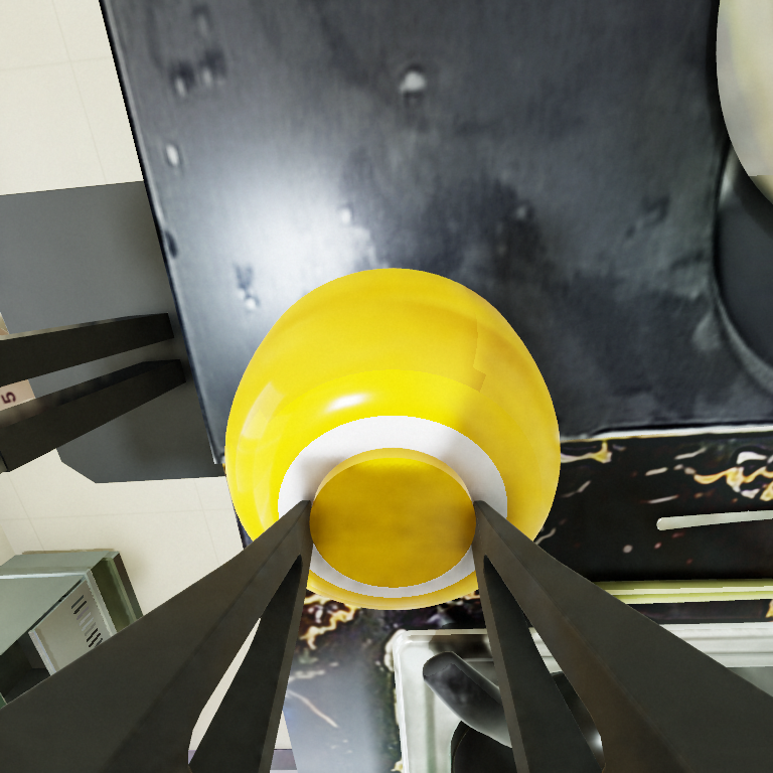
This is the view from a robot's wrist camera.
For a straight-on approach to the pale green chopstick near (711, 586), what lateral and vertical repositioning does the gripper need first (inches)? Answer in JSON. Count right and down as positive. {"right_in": 7.0, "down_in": 4.0}
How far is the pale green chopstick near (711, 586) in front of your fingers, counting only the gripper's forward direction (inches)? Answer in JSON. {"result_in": 2.2}
